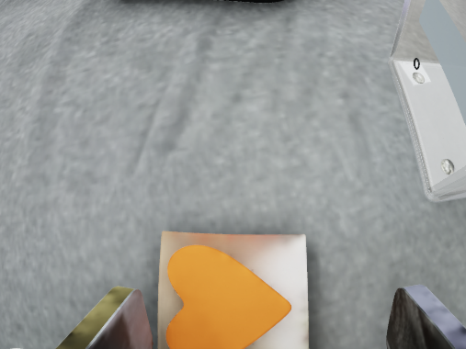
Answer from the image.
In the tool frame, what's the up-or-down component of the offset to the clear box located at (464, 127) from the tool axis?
You need 4.8 cm up.

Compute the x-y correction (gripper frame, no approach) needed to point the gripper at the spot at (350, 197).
It's 3.4 cm right and 1.8 cm up.

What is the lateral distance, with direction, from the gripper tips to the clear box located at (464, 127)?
6.3 cm right, approximately.

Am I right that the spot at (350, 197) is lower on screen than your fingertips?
No.

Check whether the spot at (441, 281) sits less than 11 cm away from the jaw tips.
Yes

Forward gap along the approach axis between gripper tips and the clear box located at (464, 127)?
I'd say 1.8 cm.

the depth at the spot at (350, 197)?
Close to 11.4 cm.

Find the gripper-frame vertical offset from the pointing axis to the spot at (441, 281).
Move 1.8 cm down.

